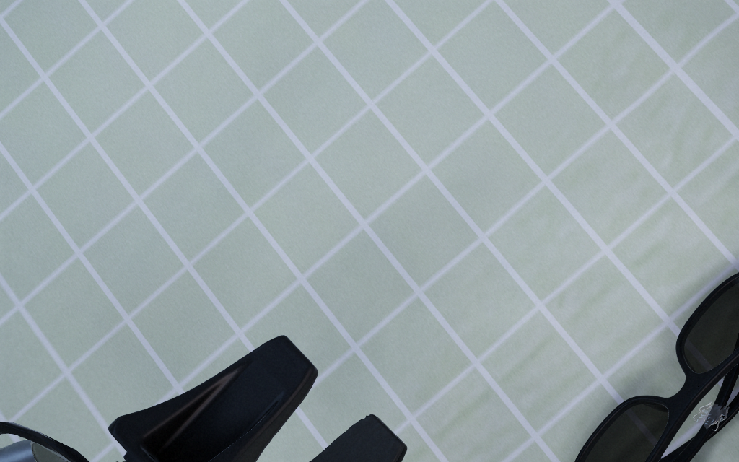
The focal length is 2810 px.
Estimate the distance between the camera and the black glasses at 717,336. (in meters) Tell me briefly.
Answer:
The camera is 1.22 m from the black glasses at 717,336.
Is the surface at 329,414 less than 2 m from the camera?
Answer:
Yes
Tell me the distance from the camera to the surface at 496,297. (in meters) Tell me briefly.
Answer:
I'd say 1.29 m.
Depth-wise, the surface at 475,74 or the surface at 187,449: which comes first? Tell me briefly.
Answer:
The surface at 187,449 is closer to the camera.
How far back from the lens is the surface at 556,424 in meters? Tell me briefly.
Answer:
Estimated at 1.25 m.
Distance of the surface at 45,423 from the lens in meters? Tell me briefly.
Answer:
Estimated at 1.35 m.
